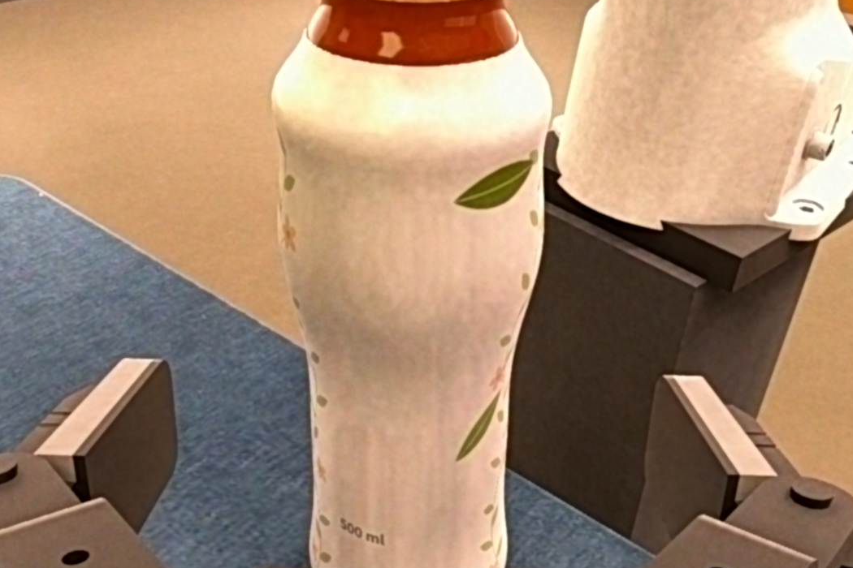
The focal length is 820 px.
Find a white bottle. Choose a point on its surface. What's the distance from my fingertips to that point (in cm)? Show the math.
Where the fingertips would meet: pixel (414, 402), depth ≈ 15.3 cm
White bottle: pixel (402, 211), depth ≈ 16.0 cm
Ahead = object depth − fingertip depth = 16.0 − 15.3 = 0.7 cm
Right of the fingertips ≈ -0.3 cm
Down from the fingertips ≈ -3.7 cm
Total distance = √(ahead² + right² + down²) = √(0.7² + (-0.3)² + (-3.7)²) = 3.8 cm
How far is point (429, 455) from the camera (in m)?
0.205
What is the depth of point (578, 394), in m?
0.533
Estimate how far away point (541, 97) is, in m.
0.166
